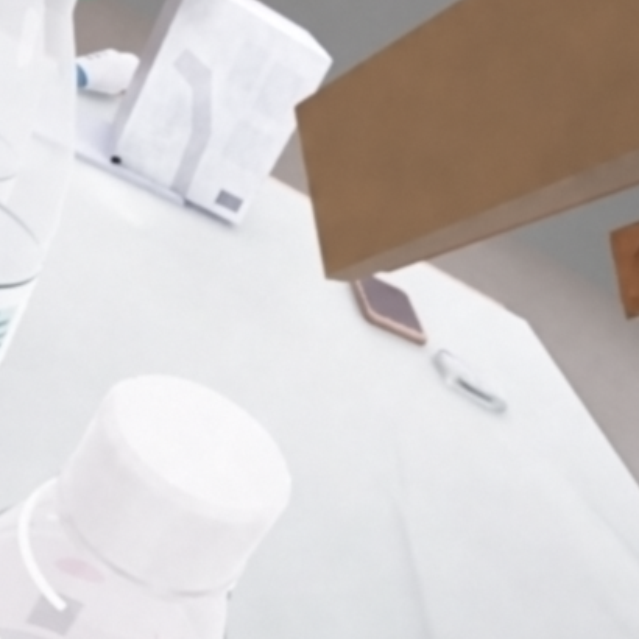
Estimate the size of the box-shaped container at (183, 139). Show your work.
Physical size ≈ 18.2 cm
Edges: (159, 185), (261, 4)
Apparent size = sqrt((261 - 159)^2 + (185 - 4)^2) = 208 px
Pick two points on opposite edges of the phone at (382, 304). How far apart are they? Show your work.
Physical size ≈ 8.0 cm
Edges: (352, 291), (422, 322)
Apparent size = sqrt((422 - 352)^2 + (322 - 291)^2) = 77 px
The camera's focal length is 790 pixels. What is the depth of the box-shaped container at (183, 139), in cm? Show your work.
Distance from the camera = focal length * physical size / apparent size = 790 * 18.2 / 208 = 69.1 cm
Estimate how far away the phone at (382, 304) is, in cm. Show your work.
Distance from the camera = focal length * physical size / apparent size = 790 * 8.0 / 77 = 82.1 cm
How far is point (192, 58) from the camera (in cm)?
68.3
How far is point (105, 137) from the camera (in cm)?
77.3
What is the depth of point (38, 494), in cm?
13.7
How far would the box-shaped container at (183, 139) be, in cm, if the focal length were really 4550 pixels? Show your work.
Distance from the camera = focal length * physical size / apparent size = 4550 * 18.2 / 208 = 398.1 cm
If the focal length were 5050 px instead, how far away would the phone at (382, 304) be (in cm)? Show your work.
Distance from the camera = focal length * physical size / apparent size = 5050 * 8.0 / 77 = 524.7 cm
